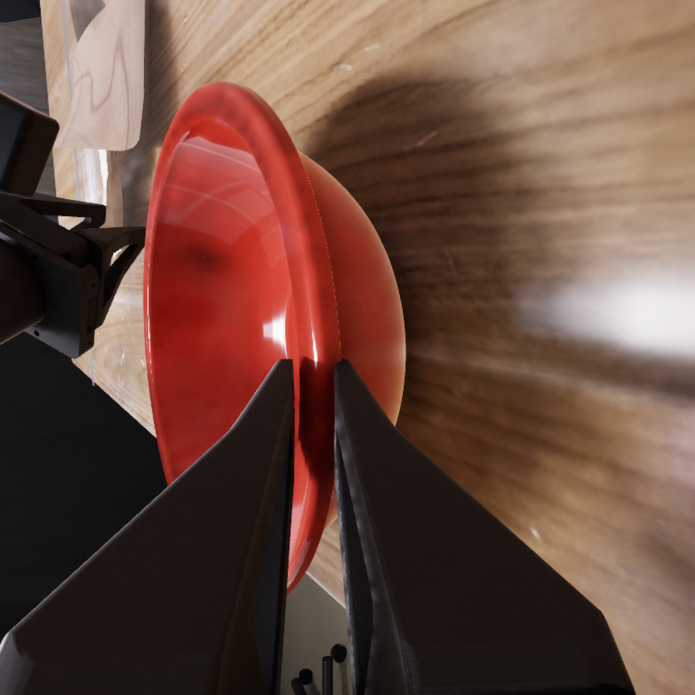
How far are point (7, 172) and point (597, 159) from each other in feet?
0.848

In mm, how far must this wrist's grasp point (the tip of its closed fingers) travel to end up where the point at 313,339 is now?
12

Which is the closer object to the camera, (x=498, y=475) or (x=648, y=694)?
(x=648, y=694)

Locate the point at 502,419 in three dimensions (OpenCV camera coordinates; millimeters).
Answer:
(41, 19, 144)

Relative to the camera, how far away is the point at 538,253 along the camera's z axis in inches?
5.13

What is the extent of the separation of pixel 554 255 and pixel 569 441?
43 mm

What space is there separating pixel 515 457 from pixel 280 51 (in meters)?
0.186

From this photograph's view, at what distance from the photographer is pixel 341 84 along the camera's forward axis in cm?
19.1

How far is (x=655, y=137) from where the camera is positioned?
10.6 centimetres

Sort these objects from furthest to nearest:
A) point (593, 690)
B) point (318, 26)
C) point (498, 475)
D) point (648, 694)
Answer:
point (318, 26), point (498, 475), point (648, 694), point (593, 690)

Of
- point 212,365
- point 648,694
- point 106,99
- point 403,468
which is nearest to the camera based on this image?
point 403,468

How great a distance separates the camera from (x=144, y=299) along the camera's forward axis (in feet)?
0.779

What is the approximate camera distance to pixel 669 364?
0.353 feet

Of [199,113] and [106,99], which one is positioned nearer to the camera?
[199,113]

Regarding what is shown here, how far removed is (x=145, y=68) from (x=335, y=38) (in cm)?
25.7

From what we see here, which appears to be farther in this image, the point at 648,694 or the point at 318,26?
the point at 318,26

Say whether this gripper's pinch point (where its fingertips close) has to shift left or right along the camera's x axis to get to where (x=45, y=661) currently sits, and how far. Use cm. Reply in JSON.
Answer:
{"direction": "left", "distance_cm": 1.7}

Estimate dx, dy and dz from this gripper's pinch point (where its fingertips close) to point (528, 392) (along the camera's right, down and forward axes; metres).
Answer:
(0.052, 0.004, 0.016)

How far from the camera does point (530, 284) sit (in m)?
0.133

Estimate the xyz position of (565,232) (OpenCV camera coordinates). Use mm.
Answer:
(49, -26, 124)

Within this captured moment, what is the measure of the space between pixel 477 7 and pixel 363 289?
0.255 feet

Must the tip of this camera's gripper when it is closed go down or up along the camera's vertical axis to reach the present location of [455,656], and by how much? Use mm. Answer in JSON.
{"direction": "down", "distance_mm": 18}

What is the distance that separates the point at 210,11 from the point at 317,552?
27.2cm

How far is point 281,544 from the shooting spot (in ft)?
0.328

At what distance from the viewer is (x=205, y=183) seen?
0.205 meters

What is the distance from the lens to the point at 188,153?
189 millimetres

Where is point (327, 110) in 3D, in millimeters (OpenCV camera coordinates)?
(-7, -86, 200)
